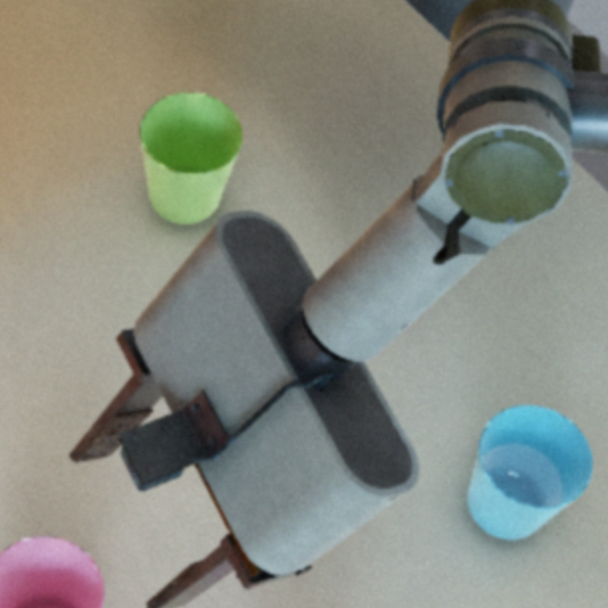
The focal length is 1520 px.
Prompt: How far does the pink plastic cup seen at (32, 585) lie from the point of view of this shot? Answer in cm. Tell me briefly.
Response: It's roughly 97.6 centimeters from the lens.

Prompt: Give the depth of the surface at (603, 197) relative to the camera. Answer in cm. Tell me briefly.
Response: The camera is 123.3 centimeters from the surface at (603, 197).

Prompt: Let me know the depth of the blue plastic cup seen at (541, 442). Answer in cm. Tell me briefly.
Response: Approximately 105.4 centimeters.

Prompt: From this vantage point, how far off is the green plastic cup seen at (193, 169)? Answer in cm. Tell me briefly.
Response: The camera is 118.8 centimeters from the green plastic cup seen at (193, 169).

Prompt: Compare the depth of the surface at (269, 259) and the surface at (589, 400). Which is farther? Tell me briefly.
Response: The surface at (589, 400), it's more distant.

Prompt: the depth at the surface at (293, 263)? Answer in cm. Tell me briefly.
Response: It's 71.8 centimeters away.

